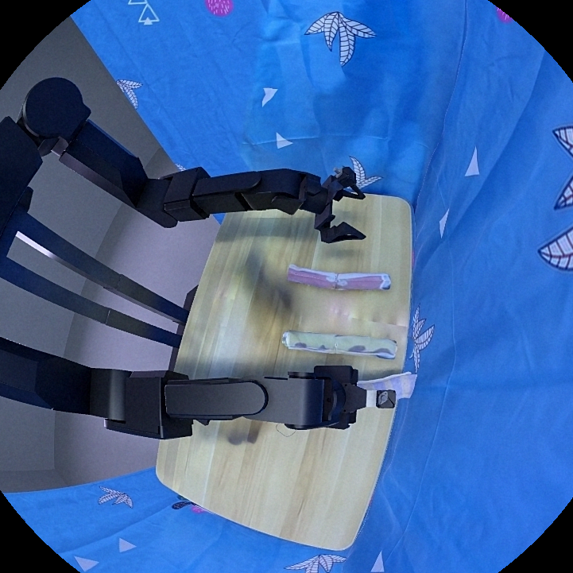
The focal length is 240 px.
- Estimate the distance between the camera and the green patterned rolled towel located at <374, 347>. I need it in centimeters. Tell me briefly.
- Looks like 49.0cm.
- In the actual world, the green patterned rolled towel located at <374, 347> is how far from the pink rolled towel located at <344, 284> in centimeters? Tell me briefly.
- They're about 16.8cm apart.
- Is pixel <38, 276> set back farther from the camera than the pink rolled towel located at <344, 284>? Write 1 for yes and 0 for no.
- 0
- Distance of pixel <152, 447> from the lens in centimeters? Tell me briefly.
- The depth is 123.0cm.
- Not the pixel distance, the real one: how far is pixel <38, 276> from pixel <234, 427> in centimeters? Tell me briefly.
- Close to 56.7cm.
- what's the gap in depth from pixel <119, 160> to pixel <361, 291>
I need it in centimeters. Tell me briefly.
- 23.6cm behind.
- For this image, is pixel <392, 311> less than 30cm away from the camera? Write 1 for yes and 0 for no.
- 0
